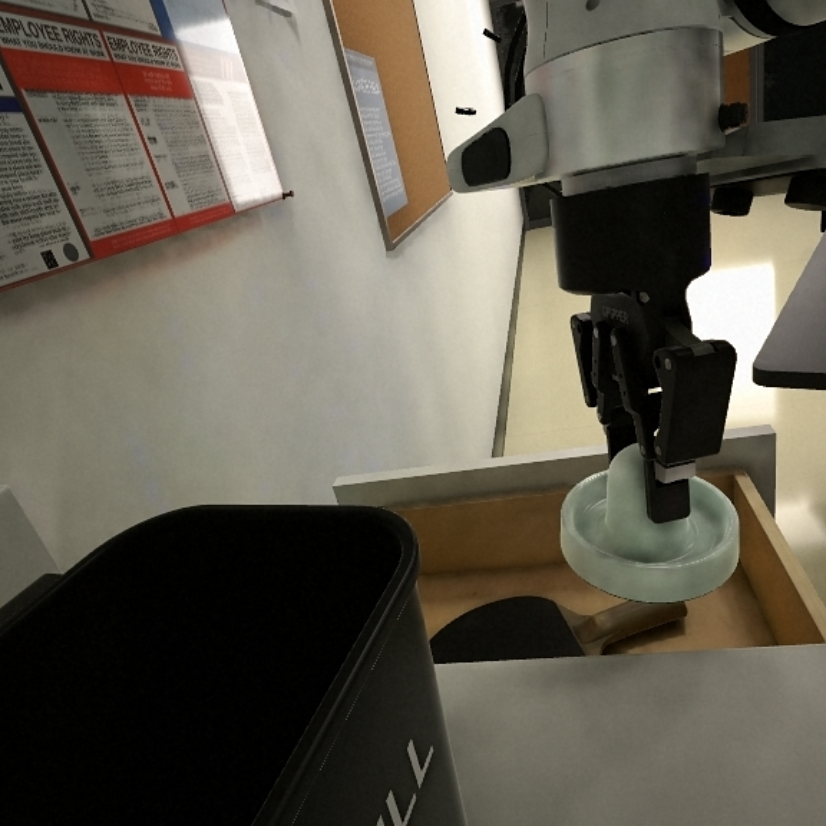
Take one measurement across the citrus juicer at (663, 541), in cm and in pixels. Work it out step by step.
True size ≈ 10.1 cm
Opposite edges: (570, 490), (729, 577)
Size in pixels = √((729 - 570)² + (577 - 490)²) = 181 px
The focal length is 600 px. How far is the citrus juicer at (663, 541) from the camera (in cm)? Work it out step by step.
Depth = focal length · true size / size in pixels = 600 · 10.1 / 181 = 33.5 cm
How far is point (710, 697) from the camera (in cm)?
29.0
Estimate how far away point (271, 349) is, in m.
0.64
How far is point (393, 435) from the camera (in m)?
1.01
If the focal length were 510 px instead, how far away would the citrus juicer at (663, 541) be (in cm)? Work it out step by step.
Depth = focal length · true size / size in pixels = 510 · 10.1 / 181 = 28.5 cm
